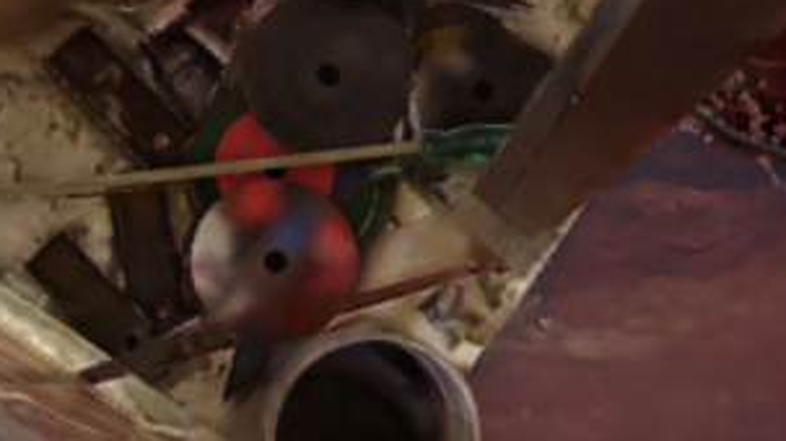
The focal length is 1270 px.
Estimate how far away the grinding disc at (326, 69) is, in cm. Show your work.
Physical size ≈ 10.3 cm
Opposite edges: (241, 79), (409, 61)
Size in the image = sqrt((409 - 241)^2 + (79 - 61)^2) = 169 px
Depth = focal length * physical size / size in the image = 1270 * 10.3 / 169 = 77.4 cm
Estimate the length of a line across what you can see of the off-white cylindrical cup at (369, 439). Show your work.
Physical size ≈ 12.0 cm
Opposite edges: (262, 439), (479, 439)
Size in the image = 479 - 262 = 217 px
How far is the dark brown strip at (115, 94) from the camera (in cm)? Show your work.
Physical size ≈ 9.0 cm
Opposite edges: (65, 41), (173, 155)
Size in the image = sqrt((173 - 65)^2 + (155 - 41)^2) = 157 px
Depth = focal length * physical size / size in the image = 1270 * 9.0 / 157 = 72.8 cm
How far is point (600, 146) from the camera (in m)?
0.519
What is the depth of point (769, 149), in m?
0.831
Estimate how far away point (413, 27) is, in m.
0.789
